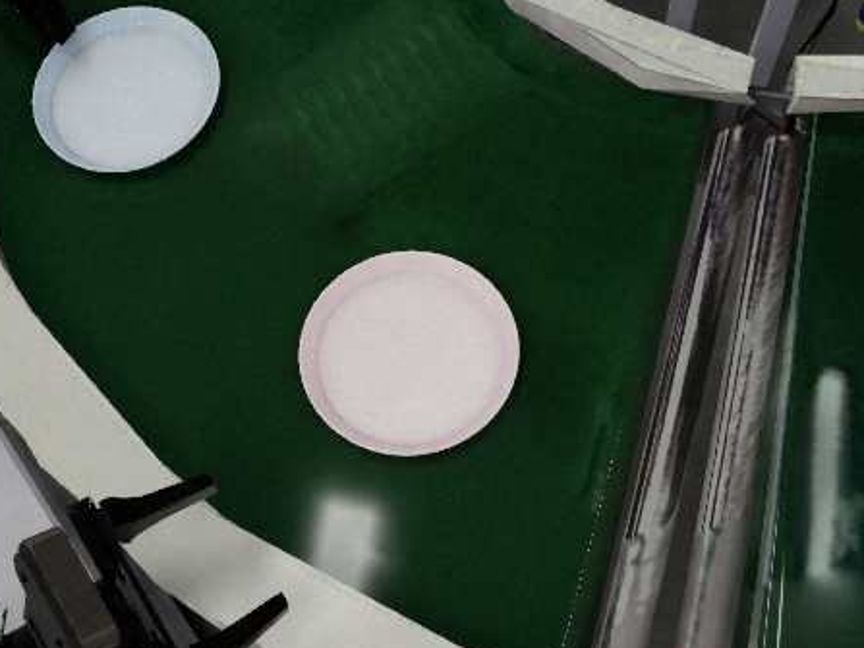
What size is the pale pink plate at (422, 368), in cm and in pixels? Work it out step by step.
Real size ≈ 18.0 cm
Opposite edges: (300, 353), (519, 353)
Size in pixels = 519 - 300 = 219 px
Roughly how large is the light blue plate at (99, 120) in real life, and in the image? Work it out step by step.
Real size ≈ 17.8 cm
Opposite edges: (33, 89), (218, 89)
Size in pixels = 218 - 33 = 185 px
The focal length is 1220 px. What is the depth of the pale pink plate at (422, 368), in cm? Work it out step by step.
Depth = focal length × real size / size in pixels = 1220 × 18.0 / 219 = 100.3 cm
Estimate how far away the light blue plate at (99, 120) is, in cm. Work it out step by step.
Depth = focal length × real size / size in pixels = 1220 × 17.8 / 185 = 117.4 cm
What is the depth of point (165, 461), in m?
1.02
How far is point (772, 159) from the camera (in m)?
1.03
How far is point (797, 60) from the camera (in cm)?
101.9
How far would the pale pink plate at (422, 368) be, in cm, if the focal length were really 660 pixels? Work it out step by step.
Depth = focal length × real size / size in pixels = 660 × 18.0 / 219 = 54.2 cm
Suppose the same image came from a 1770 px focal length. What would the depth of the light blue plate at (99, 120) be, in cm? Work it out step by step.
Depth = focal length × real size / size in pixels = 1770 × 17.8 / 185 = 170.3 cm
